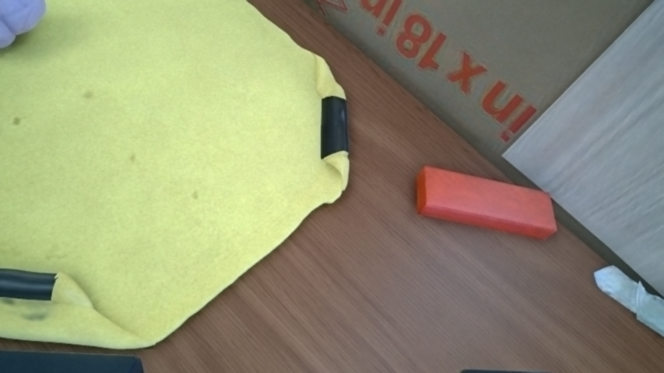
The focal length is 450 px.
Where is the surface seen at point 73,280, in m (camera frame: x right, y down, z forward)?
(-0.118, 0.043, 0.205)

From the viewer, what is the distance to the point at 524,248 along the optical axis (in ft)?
0.93

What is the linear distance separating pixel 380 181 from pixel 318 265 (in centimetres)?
7.1

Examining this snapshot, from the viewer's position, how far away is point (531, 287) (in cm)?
27.0

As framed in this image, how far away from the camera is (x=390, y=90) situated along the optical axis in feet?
1.08

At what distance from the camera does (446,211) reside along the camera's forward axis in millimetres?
272

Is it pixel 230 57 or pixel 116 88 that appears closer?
pixel 116 88

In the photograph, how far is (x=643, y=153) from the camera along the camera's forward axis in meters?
0.26

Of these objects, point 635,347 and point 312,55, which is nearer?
point 635,347

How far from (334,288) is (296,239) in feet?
0.11

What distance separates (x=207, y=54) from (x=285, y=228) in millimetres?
137

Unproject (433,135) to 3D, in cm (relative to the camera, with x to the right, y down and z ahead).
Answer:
(7.1, -3.5, 31.6)

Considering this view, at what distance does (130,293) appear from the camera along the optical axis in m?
0.21

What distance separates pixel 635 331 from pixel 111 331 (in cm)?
29.0

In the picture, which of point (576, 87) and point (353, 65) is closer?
point (576, 87)

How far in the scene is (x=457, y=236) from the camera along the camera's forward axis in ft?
0.91

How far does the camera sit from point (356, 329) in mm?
232

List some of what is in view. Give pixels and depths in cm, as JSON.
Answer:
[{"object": "red block", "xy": [454, 192], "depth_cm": 27.6}]
